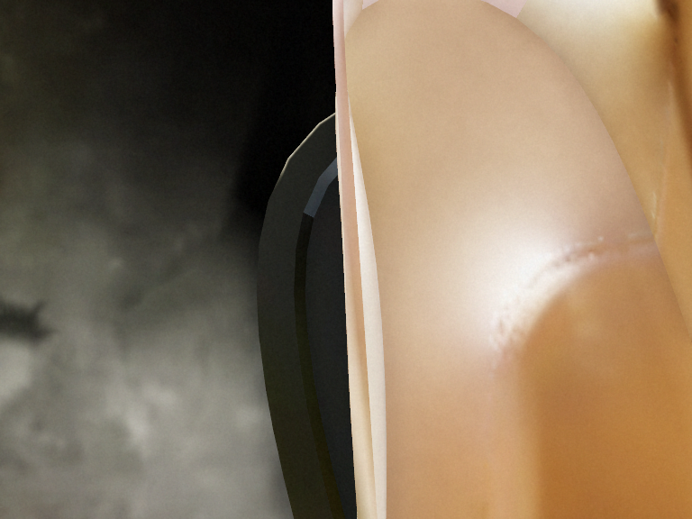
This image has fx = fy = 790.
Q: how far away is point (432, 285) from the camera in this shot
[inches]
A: 5.4 inches
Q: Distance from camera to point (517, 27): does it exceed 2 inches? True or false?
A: true
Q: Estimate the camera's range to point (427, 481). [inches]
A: 5.3 inches
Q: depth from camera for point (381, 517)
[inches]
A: 4.9 inches
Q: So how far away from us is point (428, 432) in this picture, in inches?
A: 5.4 inches
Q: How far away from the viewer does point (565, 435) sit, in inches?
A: 5.4 inches
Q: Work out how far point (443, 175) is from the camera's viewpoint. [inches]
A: 5.5 inches
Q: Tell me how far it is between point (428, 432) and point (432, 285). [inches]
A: 1.0 inches
